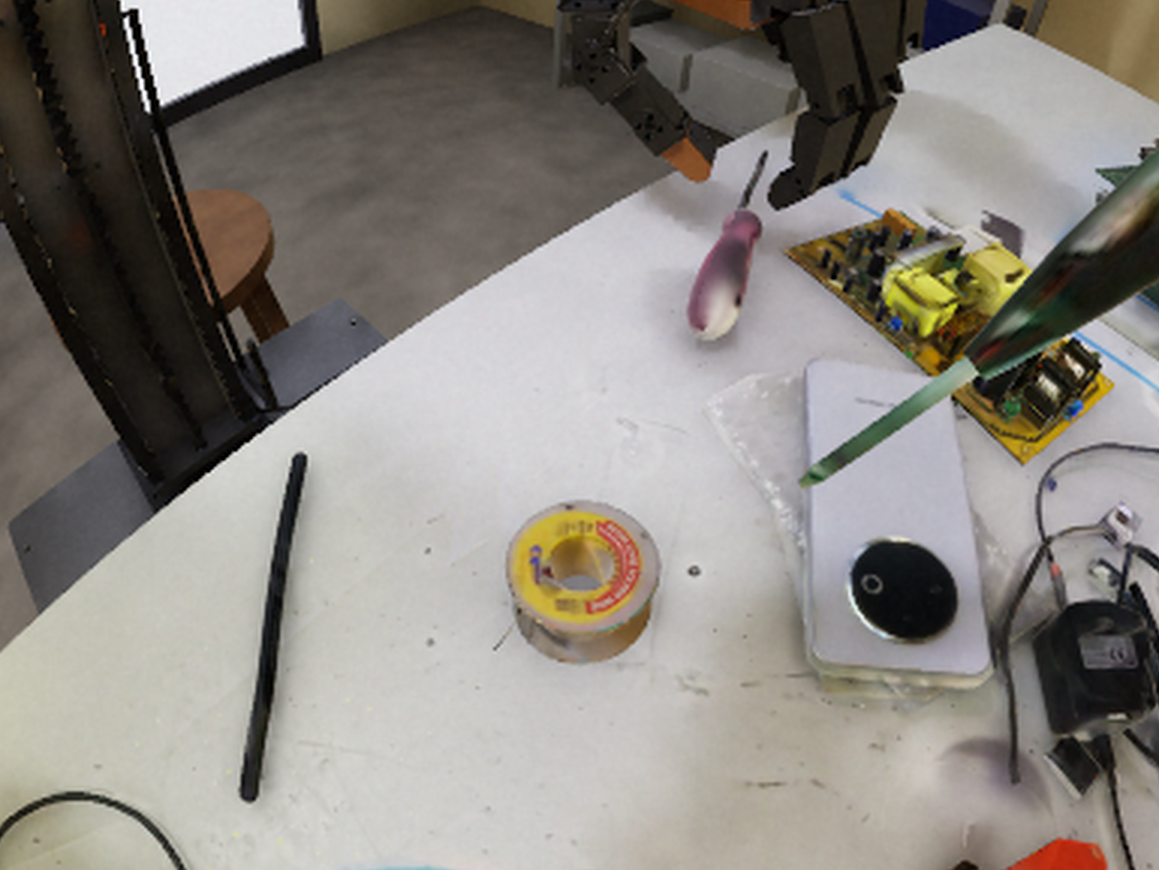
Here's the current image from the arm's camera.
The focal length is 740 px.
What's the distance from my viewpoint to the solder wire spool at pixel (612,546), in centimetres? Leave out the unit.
27.2
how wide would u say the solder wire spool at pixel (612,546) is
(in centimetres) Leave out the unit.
5.4
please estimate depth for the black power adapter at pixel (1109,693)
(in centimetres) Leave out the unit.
25.6
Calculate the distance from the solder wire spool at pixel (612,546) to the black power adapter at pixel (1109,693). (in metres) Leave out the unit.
0.210
